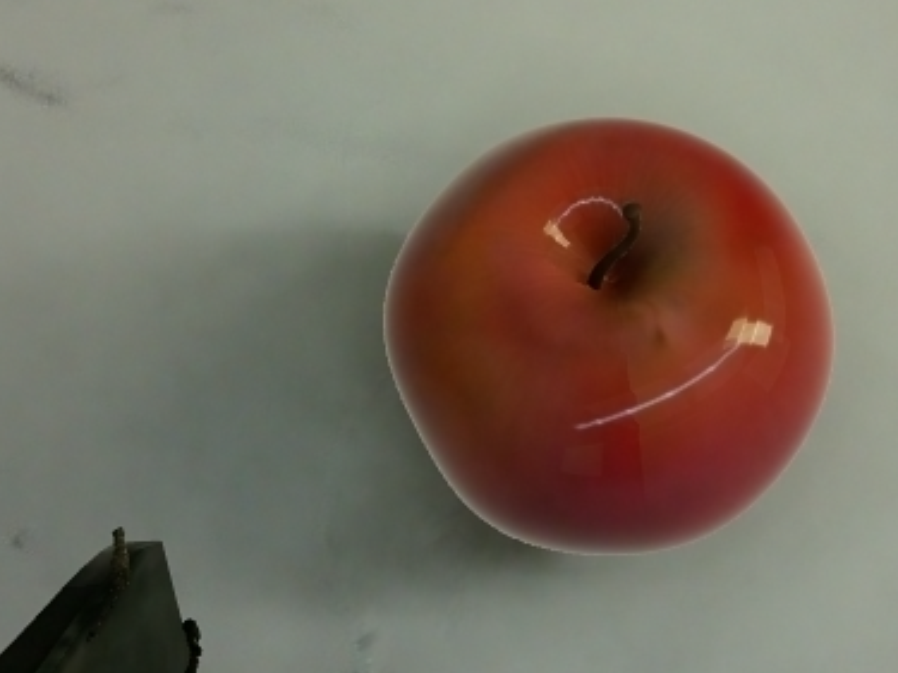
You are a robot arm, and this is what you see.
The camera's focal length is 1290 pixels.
Query: Before I do anything, I need to know how wide the red apple at [595, 281] is. Reply in plain English.
Result: Around 7cm, I'd say.
Query: Give me the depth of the red apple at [595, 281]. Reply in plain English.
Result: Its depth is about 21cm.
